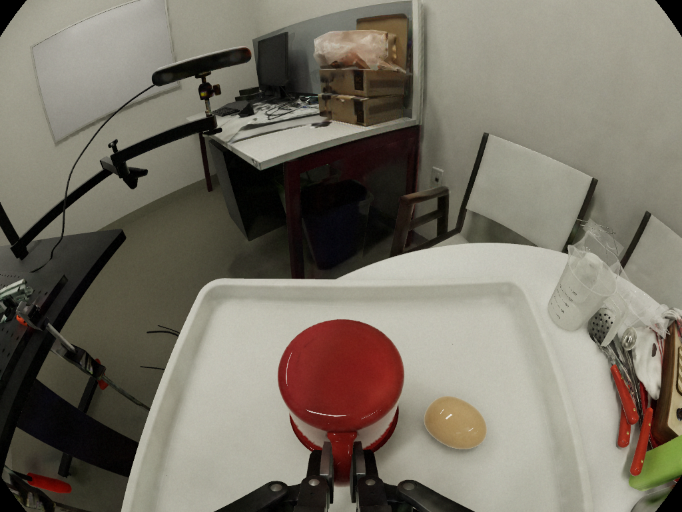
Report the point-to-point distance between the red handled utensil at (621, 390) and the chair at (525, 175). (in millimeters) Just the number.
799
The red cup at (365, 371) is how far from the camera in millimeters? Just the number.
155
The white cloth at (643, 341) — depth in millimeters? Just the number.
219
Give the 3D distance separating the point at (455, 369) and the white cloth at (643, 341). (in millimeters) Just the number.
317
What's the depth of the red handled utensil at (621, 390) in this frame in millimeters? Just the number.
187
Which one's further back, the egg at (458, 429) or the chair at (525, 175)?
chair
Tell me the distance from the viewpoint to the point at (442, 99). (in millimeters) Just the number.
1006
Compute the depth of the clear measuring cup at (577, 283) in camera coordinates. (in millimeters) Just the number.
248
